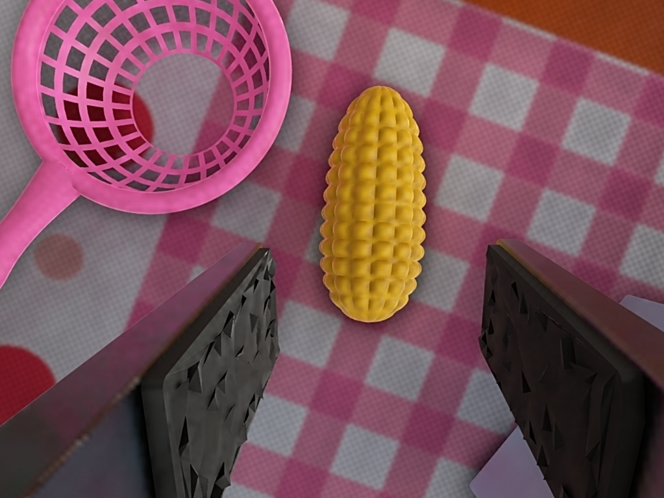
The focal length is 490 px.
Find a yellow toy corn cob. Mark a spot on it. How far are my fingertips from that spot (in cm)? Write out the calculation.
Where the fingertips would meet: at (379, 300), depth: about 9.5 cm
Yellow toy corn cob: at (369, 270), depth: about 12.3 cm
Ahead = object depth - fingertip depth = 12.3 - 9.5 = 2.8 cm
Right of the fingertips: about -0.2 cm
Down from the fingertips: about -0.6 cm
Distance = sqrt(ahead^2 + right^2 + down^2) = sqrt(2.8^2 + (-0.2)^2 + (-0.6)^2) = 2.9 cm
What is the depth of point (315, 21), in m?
0.145
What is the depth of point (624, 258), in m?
0.146
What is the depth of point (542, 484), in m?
0.121
